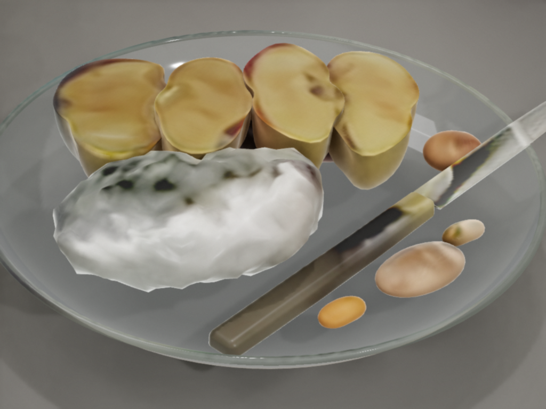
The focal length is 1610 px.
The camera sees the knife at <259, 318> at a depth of 55.7cm.
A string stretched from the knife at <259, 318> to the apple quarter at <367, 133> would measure 9.5cm.
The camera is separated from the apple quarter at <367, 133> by 61.1cm.
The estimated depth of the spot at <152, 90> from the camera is 64.0cm.
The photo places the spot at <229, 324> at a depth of 55.5cm.
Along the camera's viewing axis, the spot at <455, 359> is 57.6cm out.
